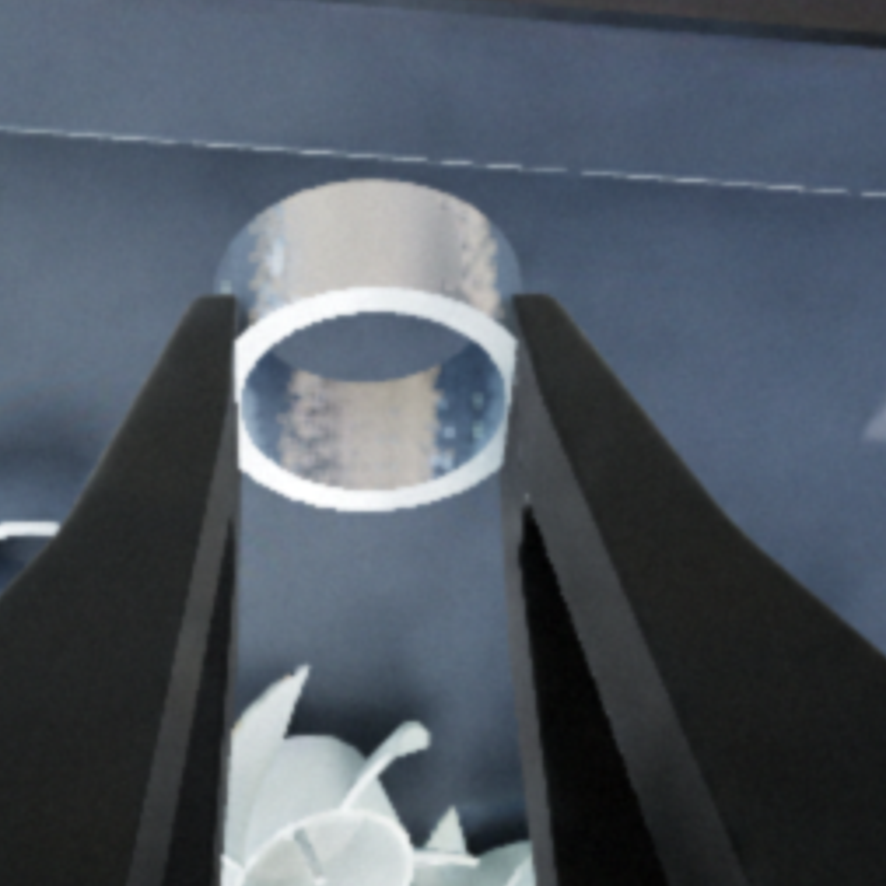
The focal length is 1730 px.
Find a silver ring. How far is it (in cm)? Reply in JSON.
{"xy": [358, 471], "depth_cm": 13.2}
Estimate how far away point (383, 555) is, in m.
0.220
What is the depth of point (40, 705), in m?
0.077
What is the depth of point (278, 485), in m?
0.130
